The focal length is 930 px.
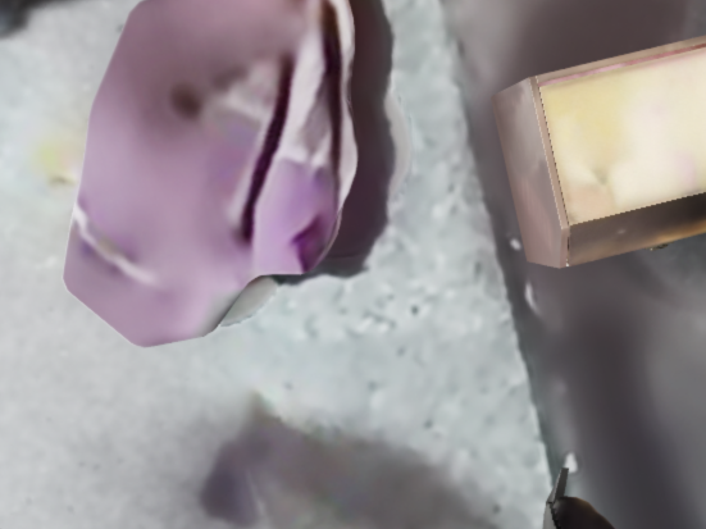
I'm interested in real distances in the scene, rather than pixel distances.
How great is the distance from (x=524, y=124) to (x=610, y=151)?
4.8 centimetres

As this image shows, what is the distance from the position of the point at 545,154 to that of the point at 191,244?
187mm

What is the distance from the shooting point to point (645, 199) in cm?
48.7

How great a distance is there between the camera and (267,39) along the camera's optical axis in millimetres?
485

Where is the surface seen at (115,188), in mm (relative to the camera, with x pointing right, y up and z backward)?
(-124, 40, -487)

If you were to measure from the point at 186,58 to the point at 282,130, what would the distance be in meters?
0.062

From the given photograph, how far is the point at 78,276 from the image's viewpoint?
0.503 metres

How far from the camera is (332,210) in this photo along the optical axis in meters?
0.481

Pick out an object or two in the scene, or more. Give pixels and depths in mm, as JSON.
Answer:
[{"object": "purple cloth", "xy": [264, 123], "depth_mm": 473}, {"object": "small brown box", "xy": [673, 133], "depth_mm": 487}]

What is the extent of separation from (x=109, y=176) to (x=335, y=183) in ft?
0.391

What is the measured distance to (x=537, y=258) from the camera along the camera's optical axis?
0.543 metres

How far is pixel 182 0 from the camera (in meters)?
0.490

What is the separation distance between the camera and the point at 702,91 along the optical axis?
48.7cm

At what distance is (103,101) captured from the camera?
0.498 metres

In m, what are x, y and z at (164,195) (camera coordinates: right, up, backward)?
(-0.097, 0.036, -0.480)
